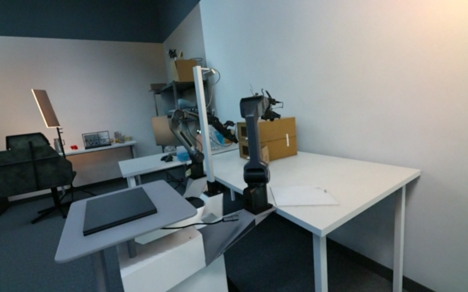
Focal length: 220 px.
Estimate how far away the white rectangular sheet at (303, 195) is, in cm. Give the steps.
True span ≈ 23.7 cm
Endpoints: (272, 196), (330, 195)
Apparent span = sqrt((330 - 272)^2 + (196 - 195)^2) = 58 px
Distance from the camera = focal length * true span / apparent span = 220 * 23.7 / 58 = 89.9 cm
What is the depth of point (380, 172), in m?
1.131
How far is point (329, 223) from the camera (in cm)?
72.2
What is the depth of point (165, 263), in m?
0.791
